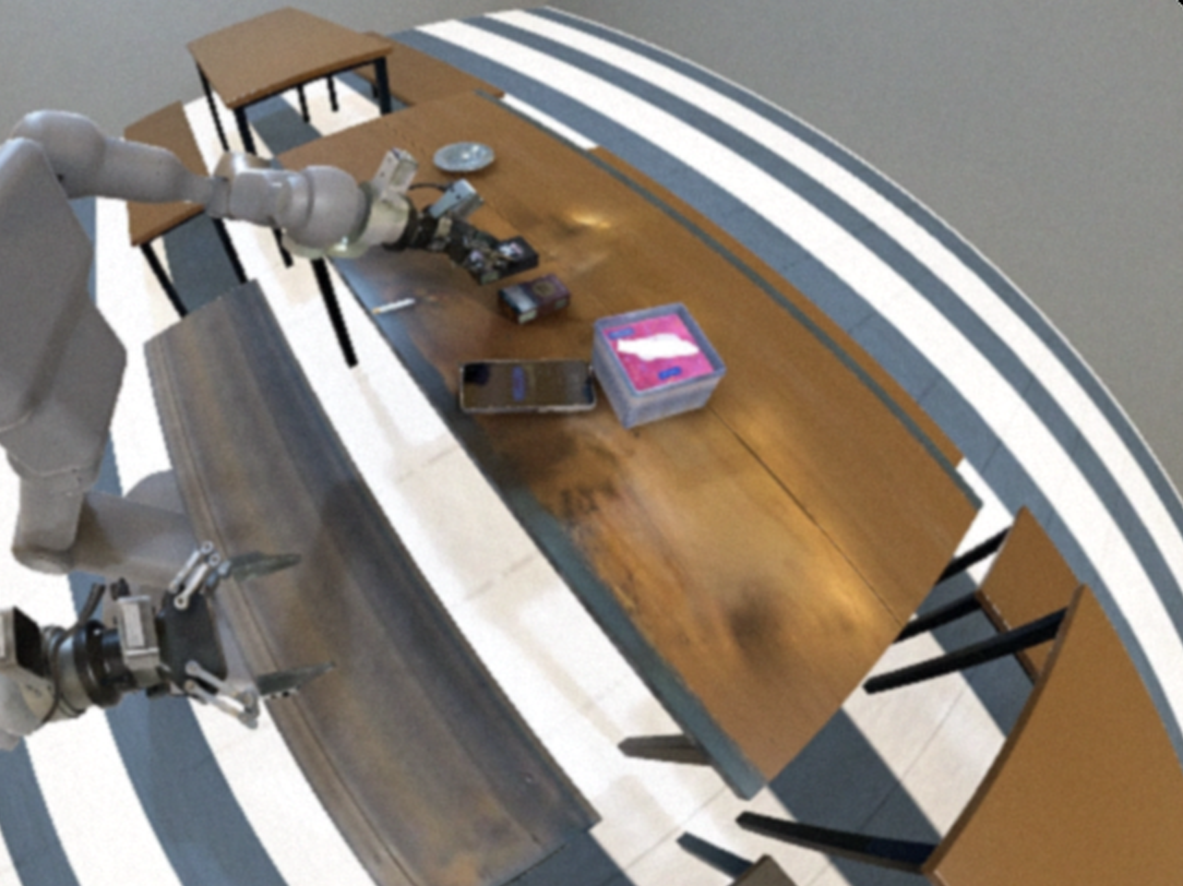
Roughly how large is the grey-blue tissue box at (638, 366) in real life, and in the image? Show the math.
True size ≈ 15.5 cm
Opposite edges: (598, 378), (711, 345)
Size in the image = √((711 - 598)² + (378 - 345)²) = 118 px
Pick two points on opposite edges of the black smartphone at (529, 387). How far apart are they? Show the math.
True size ≈ 17.4 cm
Opposite edges: (461, 387), (593, 387)
Size in the image = 593 - 461 = 132 px
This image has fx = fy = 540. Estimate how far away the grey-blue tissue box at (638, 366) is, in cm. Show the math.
Depth = focal length × true size / size in the image = 540 × 15.5 / 118 = 70.9 cm
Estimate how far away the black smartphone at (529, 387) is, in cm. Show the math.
Depth = focal length × true size / size in the image = 540 × 17.4 / 132 = 71.2 cm
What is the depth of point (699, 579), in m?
0.600
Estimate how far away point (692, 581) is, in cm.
59.8
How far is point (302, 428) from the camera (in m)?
1.026
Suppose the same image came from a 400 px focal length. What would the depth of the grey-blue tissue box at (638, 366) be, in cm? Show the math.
Depth = focal length × true size / size in the image = 400 × 15.5 / 118 = 52.5 cm
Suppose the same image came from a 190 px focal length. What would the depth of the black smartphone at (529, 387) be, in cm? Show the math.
Depth = focal length × true size / size in the image = 190 × 17.4 / 132 = 25.0 cm
